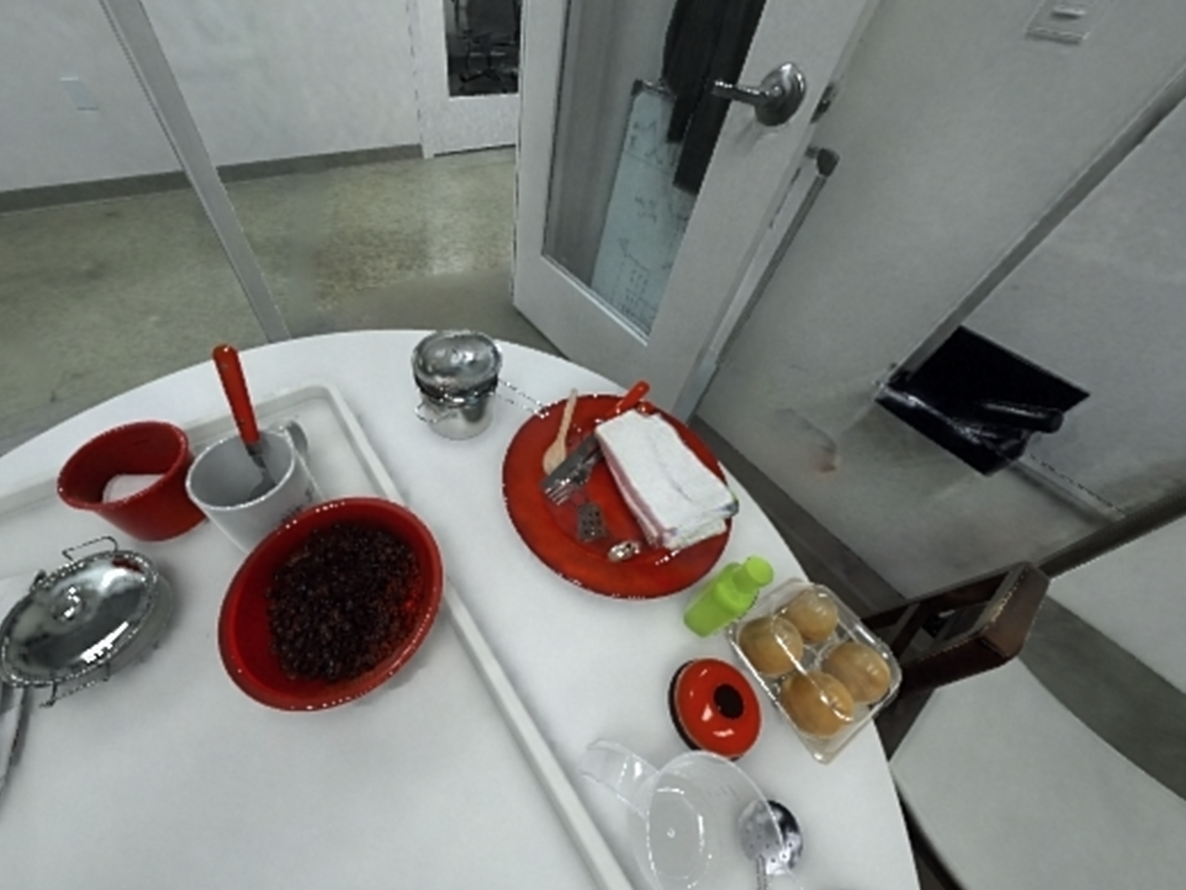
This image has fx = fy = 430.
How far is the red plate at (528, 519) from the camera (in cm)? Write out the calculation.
Real span ≈ 23.8 cm
Edges: (508, 447), (694, 584)
Span in pixels = √((694 − 508)² + (584 − 447)²) = 231 px
Depth = focal length × real span / span in pixels = 430 × 23.8 / 231 = 44.3 cm
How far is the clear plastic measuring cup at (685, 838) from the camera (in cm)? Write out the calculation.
Real span ≈ 8.9 cm
Edges: (640, 867), (760, 791)
Span in pixels = √((760 − 640)² + (867 − 791)²) = 142 px
Depth = focal length × real span / span in pixels = 430 × 8.9 / 142 = 27.0 cm
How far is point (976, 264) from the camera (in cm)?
76.1
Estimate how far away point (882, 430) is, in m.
0.99
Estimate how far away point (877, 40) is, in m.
0.76
